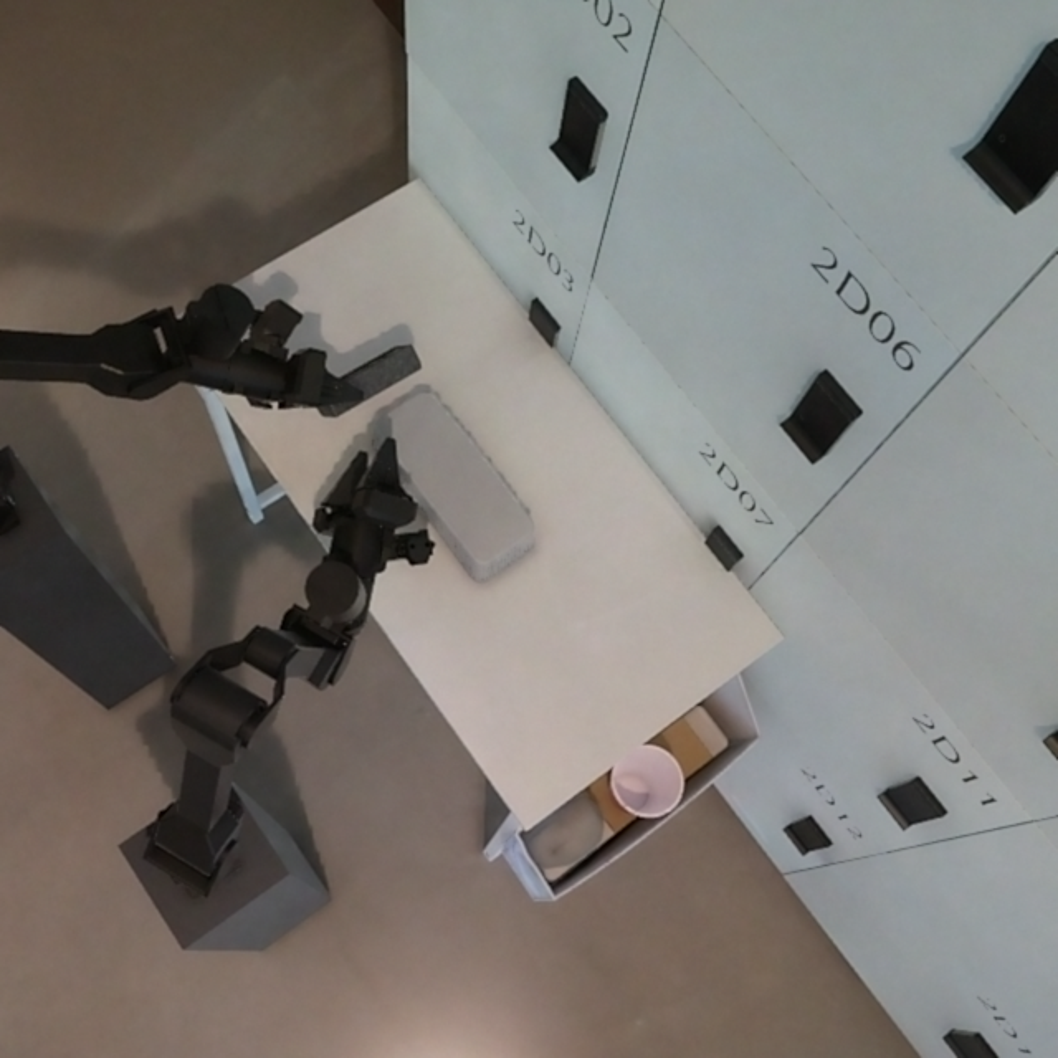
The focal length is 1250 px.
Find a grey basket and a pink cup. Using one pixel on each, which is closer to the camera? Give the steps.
Grey basket: at (481, 506), depth ≈ 151.7 cm
Pink cup: at (642, 795), depth ≈ 173.6 cm
Compare the depths: 151.7 < 173.6
Answer: grey basket
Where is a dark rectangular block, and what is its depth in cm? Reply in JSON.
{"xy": [371, 379], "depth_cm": 142.5}
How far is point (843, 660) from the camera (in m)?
1.462
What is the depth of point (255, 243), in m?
2.530
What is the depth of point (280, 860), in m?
1.426
